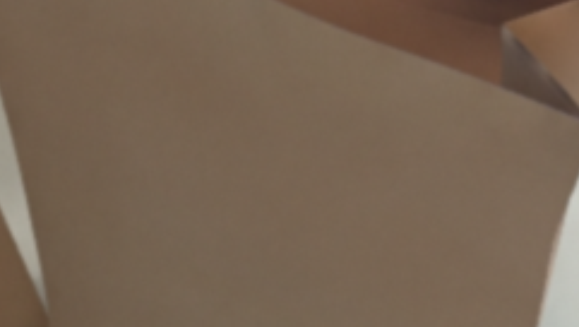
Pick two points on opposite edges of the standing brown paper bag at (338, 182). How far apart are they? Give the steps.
Real size ≈ 20.9 cm
Edges: (0, 95), (559, 239)
Size in pixels = √((559 − 0)² + (239 − 95)²) = 577 px
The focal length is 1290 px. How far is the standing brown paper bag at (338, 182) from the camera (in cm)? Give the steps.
Depth = focal length × real size / size in pixels = 1290 × 20.9 / 577 = 46.7 cm
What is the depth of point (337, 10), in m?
0.450
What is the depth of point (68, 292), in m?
0.561
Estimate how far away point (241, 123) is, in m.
0.444
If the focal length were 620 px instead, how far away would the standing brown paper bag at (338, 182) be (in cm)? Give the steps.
Depth = focal length × real size / size in pixels = 620 × 20.9 / 577 = 22.5 cm
